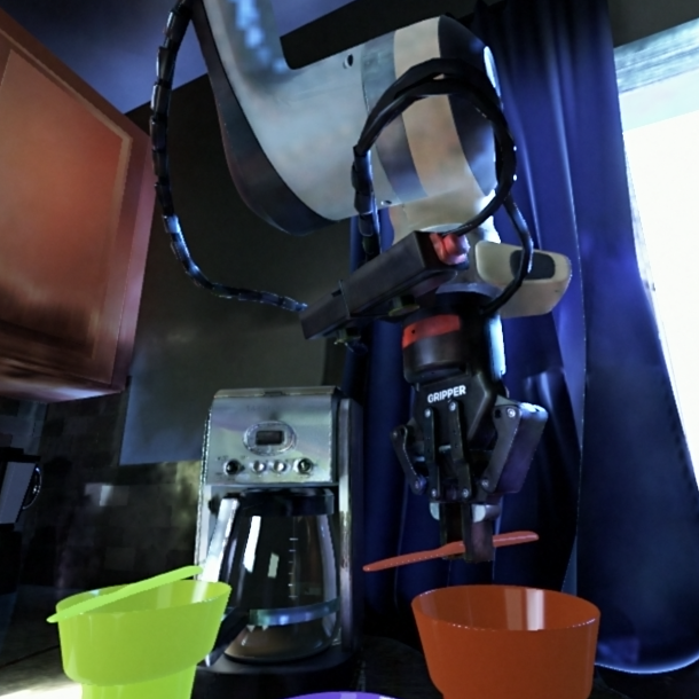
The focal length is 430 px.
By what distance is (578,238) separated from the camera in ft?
2.233

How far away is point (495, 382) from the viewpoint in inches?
11.27

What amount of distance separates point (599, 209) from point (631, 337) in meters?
0.226

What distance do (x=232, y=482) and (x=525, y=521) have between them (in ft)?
1.379

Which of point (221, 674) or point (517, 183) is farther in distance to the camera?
point (517, 183)

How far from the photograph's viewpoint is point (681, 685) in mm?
413

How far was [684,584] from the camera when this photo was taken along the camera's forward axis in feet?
1.448

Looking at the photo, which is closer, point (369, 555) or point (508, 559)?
point (508, 559)

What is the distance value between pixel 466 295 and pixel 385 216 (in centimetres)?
67.1

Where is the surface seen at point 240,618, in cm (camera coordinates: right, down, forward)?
(-11.7, 29.0, 45.5)

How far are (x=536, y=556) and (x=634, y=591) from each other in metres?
0.128

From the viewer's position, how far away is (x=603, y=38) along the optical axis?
79.8 centimetres

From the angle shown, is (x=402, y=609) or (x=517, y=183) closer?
(x=402, y=609)

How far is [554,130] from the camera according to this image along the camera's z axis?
80.9 cm

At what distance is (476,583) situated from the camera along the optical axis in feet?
1.913

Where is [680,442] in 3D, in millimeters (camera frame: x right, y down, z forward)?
(423, 120, 514)

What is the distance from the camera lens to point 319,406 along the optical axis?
0.534m

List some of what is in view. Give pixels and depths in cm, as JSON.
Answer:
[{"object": "red-orange utensil", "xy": [382, 565], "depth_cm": 22.3}, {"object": "yellow-green utensil", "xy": [88, 603], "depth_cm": 30.5}, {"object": "orange bowl", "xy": [515, 667], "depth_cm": 21.3}]
